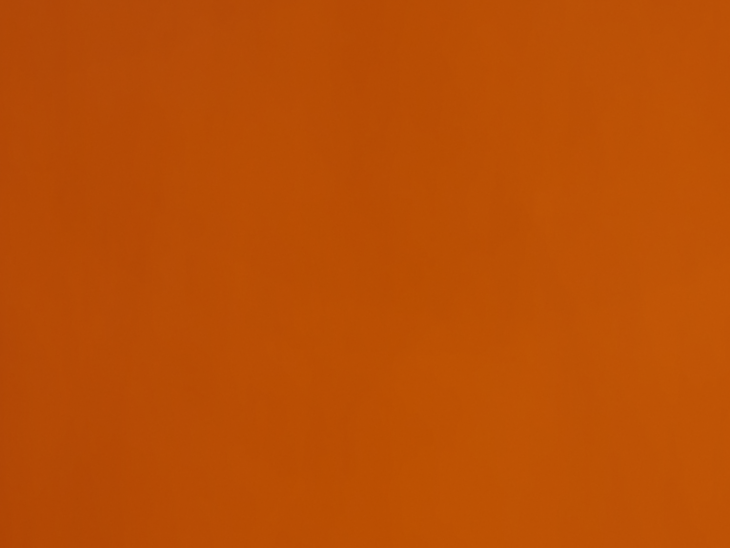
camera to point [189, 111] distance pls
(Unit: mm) 32
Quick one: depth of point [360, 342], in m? 0.031
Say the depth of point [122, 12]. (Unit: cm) 3.3
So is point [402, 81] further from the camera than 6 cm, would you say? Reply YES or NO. NO
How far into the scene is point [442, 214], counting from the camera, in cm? 3.1
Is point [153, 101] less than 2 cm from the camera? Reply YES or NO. NO
